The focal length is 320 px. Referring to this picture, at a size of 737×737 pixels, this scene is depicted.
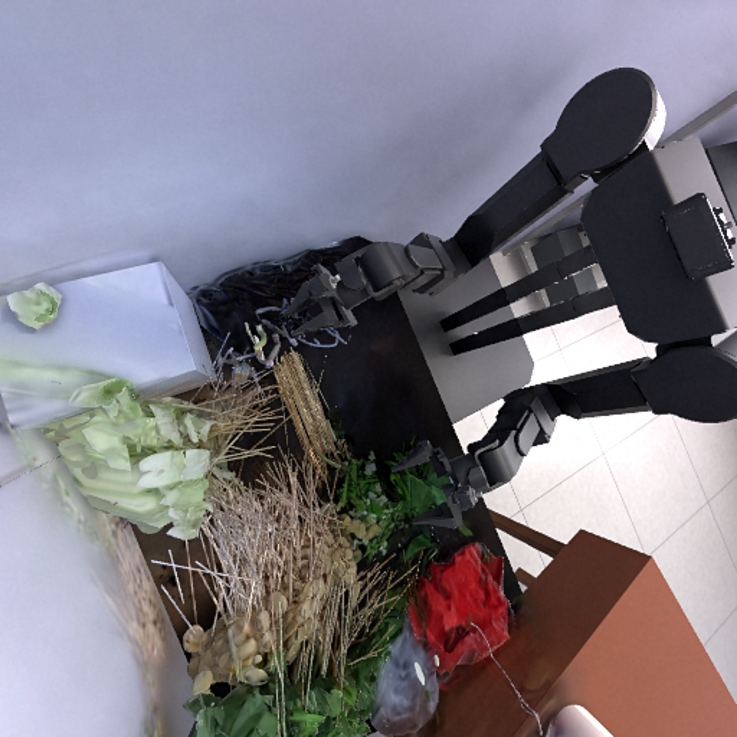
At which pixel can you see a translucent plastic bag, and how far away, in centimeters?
[398, 678], 71.4 centimeters

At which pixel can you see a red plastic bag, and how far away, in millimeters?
(436, 621), 734 millimeters

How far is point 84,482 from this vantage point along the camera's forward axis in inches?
20.19

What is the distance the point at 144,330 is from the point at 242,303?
0.251m

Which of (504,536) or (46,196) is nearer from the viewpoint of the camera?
(46,196)

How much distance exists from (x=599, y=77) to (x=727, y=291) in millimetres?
339

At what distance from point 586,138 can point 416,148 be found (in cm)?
24.8

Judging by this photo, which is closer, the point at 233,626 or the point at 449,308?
the point at 233,626

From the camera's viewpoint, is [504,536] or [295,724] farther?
[504,536]

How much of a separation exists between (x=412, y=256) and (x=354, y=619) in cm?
77.2

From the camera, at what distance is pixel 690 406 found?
0.473m

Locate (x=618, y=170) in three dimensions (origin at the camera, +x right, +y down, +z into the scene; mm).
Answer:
(369, -293, 468)

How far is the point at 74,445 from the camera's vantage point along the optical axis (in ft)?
1.582

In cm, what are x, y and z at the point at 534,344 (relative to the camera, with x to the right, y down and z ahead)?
(86.3, -12.3, 164.1)

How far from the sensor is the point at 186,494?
0.526 m

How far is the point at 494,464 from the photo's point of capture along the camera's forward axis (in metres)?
0.549

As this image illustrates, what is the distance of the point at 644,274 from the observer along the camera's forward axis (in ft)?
1.538

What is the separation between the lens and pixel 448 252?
71.7cm

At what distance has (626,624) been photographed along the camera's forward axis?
71.8 cm
